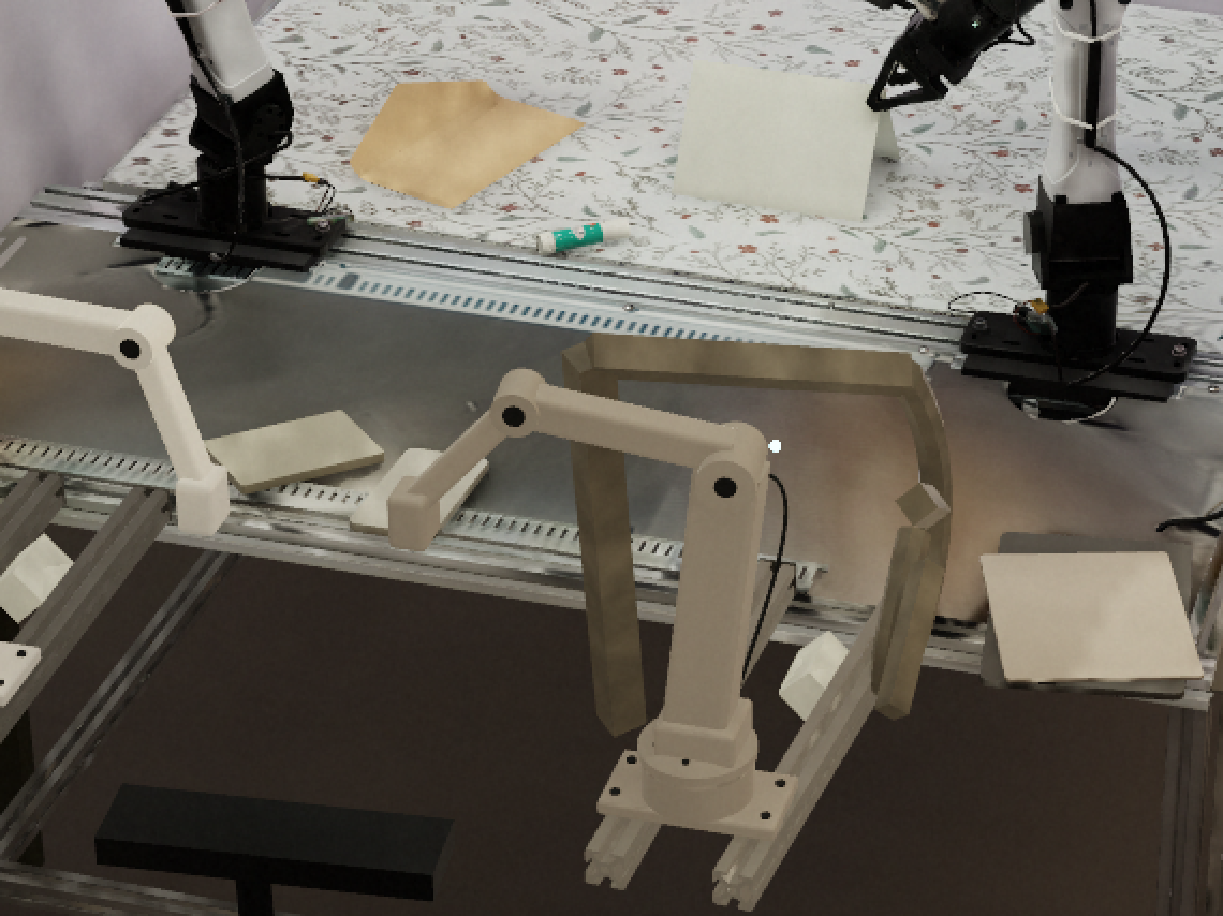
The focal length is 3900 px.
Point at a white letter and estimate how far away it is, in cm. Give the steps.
Location: (824, 131)
Opposite edges: (682, 125), (900, 158)
Span in pixels = √((900 − 682)² + (158 − 125)²) = 220 px
Actual span ≈ 22.2 cm
Distance from the camera = focal length × actual span / span in pixels = 3900 × 22.2 / 220 = 393.5 cm
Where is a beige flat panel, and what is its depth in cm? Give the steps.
Location: (1071, 606)
Opposite edges: (989, 608), (1188, 622)
Span in pixels = √((1188 − 989)² + (622 − 608)²) = 199 px
Actual span ≈ 15.5 cm
Distance from the camera = focal length × actual span / span in pixels = 3900 × 15.5 / 199 = 303.8 cm
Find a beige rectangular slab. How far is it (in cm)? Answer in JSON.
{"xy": [344, 447], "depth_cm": 327.7}
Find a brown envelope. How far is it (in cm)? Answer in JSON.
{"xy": [404, 140], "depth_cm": 377.9}
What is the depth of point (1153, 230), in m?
3.65
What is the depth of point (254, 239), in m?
3.58
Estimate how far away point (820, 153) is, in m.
3.67
